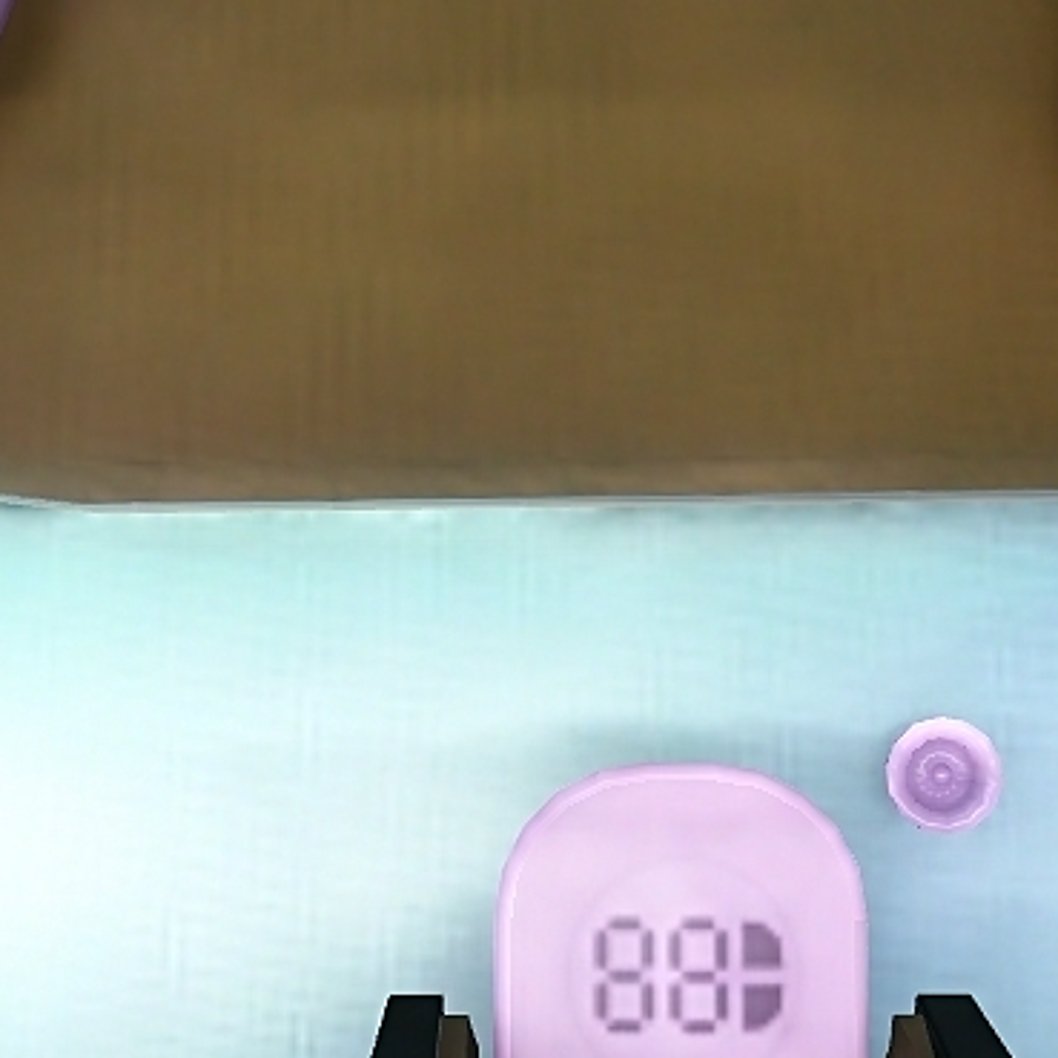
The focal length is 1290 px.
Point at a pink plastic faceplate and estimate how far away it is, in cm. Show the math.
Location: (678, 1022)
Edge pixels: (493, 1037), (868, 1037)
Span in pixels = 868 - 493 = 375 px
Actual span ≈ 2.8 cm
Depth = focal length · actual span / span in pixels = 1290 · 2.8 / 375 = 9.6 cm
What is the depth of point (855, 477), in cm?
12.8
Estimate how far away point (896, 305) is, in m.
0.13
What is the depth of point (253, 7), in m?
0.13
